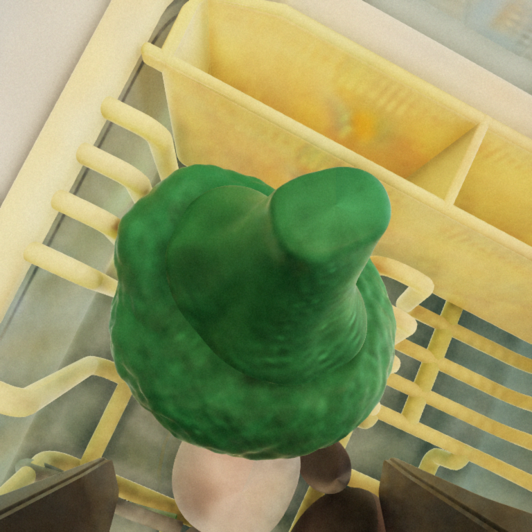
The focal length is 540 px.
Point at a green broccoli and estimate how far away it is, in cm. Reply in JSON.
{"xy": [242, 329], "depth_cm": 7.2}
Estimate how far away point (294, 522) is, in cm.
13.8
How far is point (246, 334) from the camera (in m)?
0.072
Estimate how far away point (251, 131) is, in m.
0.094
